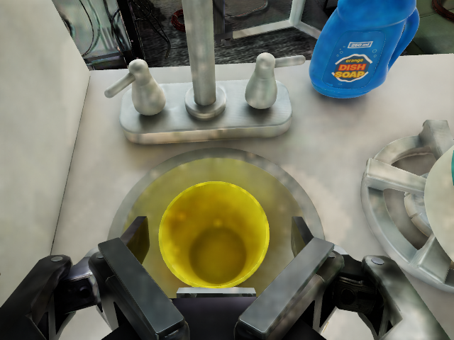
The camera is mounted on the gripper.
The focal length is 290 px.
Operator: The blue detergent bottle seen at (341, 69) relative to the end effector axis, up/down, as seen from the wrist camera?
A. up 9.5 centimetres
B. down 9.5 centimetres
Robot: A
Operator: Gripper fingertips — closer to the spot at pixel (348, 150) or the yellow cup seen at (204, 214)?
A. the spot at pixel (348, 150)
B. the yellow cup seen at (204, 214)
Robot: B
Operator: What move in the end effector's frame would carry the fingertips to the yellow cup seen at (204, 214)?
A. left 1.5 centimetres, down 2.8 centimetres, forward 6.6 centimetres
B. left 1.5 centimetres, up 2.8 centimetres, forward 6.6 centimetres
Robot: A
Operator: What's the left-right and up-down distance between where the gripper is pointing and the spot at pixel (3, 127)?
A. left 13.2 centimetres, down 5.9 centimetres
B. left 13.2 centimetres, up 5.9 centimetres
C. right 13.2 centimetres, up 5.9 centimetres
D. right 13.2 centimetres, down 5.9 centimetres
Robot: B
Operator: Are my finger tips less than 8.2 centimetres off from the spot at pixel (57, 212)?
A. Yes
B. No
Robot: B
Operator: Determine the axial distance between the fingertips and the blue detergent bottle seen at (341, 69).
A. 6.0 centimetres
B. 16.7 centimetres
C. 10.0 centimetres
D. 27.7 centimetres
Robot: C
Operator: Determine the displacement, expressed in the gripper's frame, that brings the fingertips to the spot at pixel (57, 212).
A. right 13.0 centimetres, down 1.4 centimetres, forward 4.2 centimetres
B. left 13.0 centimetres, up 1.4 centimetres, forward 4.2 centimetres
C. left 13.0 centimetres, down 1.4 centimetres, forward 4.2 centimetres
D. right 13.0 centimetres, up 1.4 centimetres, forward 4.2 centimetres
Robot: C
